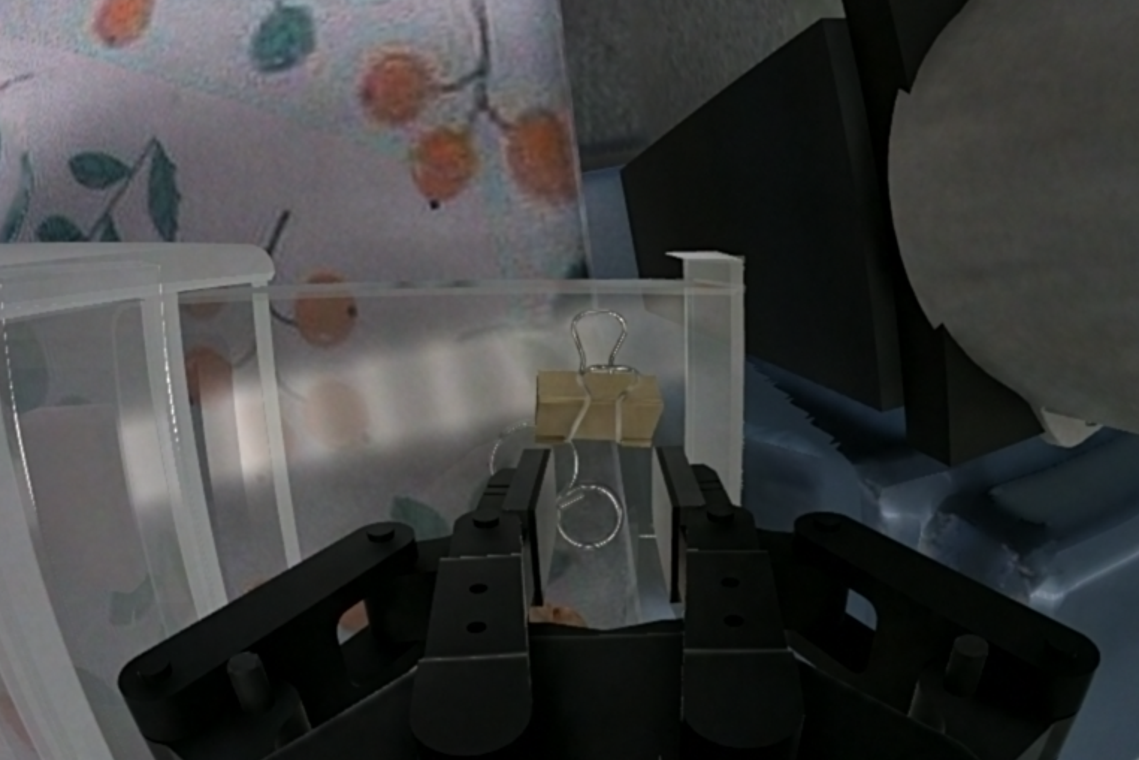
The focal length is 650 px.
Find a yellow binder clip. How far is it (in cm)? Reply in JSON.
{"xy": [577, 409], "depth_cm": 17.3}
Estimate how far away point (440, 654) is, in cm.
6.8
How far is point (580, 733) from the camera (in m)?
0.064
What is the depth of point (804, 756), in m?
0.059
